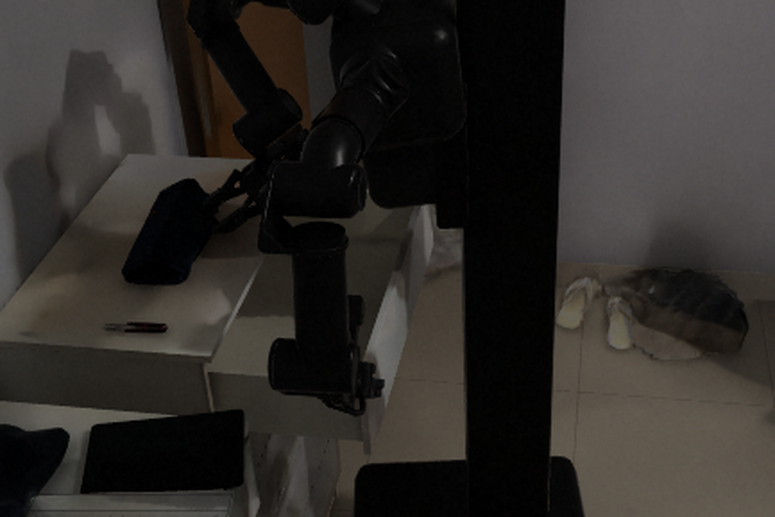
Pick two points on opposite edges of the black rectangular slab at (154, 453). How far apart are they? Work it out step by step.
Real span ≈ 25.5 cm
Endpoints: (86, 457), (245, 448)
Span in the image = √((245 − 86)² + (457 − 448)²) = 159 px
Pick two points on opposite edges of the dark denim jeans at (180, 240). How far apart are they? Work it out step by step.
Real span ≈ 13.6 cm
Endpoints: (144, 222), (202, 251)
Span in the image = √((202 − 144)² + (251 − 222)²) = 65 px
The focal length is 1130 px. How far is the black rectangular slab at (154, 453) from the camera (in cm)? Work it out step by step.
Depth = focal length × real span ÷ span in the image = 1130 × 25.5 ÷ 159 = 181.2 cm
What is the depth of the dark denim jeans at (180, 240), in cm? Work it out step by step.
Depth = focal length × real span ÷ span in the image = 1130 × 13.6 ÷ 65 = 236.4 cm
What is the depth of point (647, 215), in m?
3.753
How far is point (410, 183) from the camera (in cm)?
205.7
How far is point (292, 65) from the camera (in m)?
3.573
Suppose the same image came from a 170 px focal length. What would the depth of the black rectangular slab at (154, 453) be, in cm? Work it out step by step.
Depth = focal length × real span ÷ span in the image = 170 × 25.5 ÷ 159 = 27.3 cm
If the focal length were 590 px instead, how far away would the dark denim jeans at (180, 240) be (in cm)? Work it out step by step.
Depth = focal length × real span ÷ span in the image = 590 × 13.6 ÷ 65 = 123.4 cm
